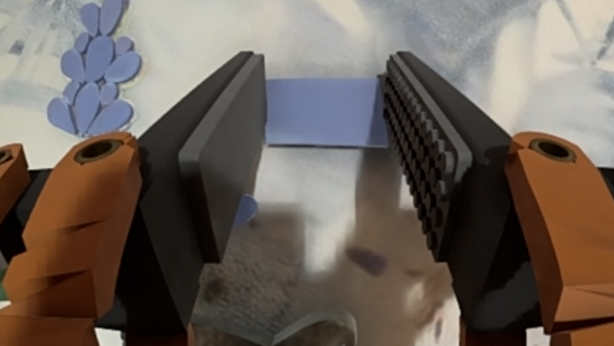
how far do I still have to push forward to be even with the periwinkle-blue petal at <83, 105>
I need it in mm. Leave out the unit.
6
For alignment with the periwinkle-blue petal at <83, 105>, is a rightward move of the end effector required? Yes or no?
no
